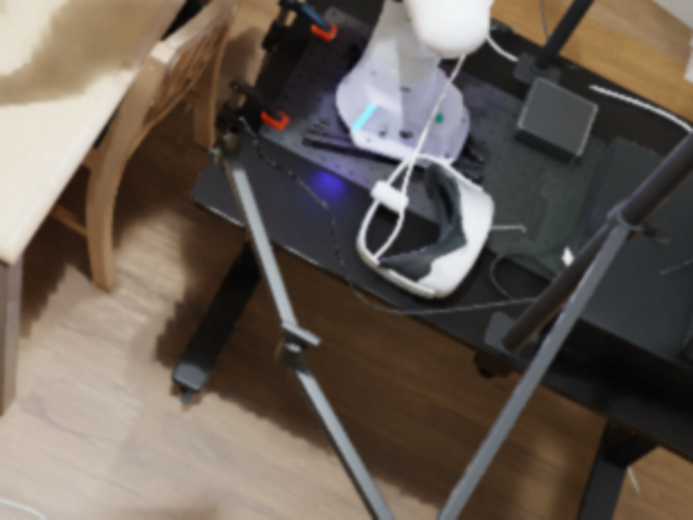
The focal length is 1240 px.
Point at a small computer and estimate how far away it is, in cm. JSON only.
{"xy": [560, 118], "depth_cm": 207.5}
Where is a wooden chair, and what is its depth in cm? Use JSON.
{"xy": [202, 59], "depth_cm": 218.8}
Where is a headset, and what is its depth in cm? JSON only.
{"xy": [452, 197], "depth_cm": 189.3}
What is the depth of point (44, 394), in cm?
247.9
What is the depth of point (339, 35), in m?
2.11
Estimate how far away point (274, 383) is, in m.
2.59
